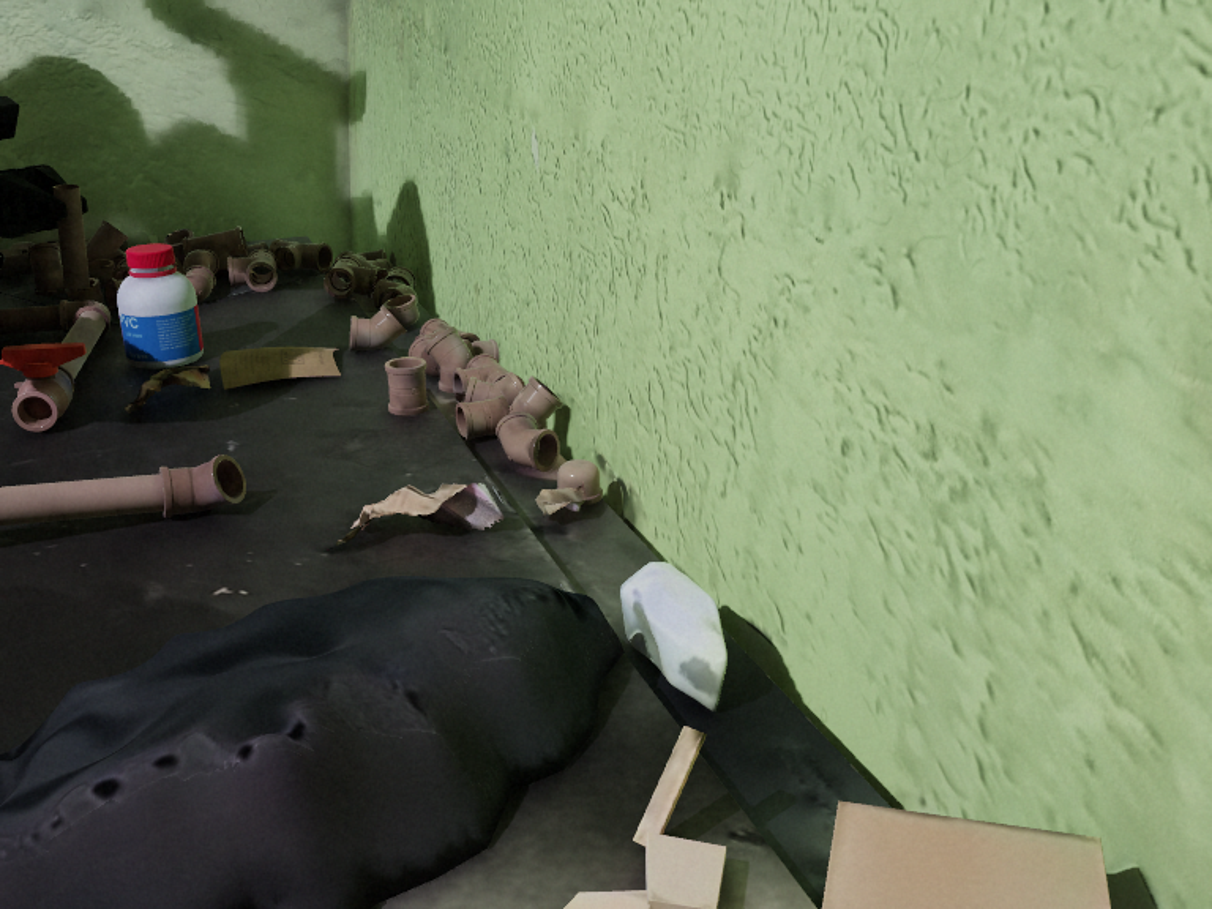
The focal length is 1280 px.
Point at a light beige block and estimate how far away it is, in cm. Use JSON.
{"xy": [688, 860], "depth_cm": 53.8}
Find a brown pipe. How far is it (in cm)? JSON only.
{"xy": [78, 270], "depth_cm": 138.1}
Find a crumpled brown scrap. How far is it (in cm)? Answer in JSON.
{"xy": [191, 374], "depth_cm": 114.0}
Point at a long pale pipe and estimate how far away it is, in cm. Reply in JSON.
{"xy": [65, 505], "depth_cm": 85.8}
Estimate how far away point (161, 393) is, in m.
1.150
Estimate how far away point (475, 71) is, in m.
1.219
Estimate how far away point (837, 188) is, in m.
0.665
